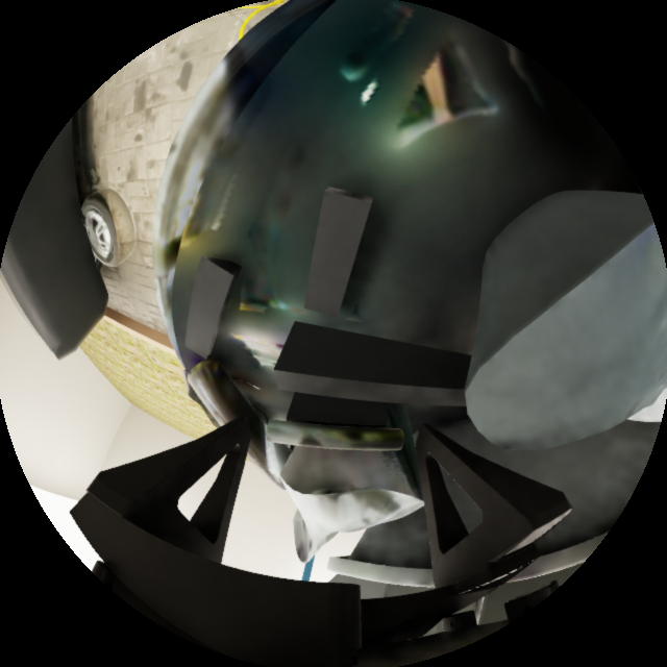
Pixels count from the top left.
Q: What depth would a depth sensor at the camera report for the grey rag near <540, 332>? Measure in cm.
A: 2.7cm
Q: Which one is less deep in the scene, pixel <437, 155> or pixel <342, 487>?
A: pixel <437, 155>
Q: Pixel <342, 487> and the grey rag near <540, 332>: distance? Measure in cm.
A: 10.1cm
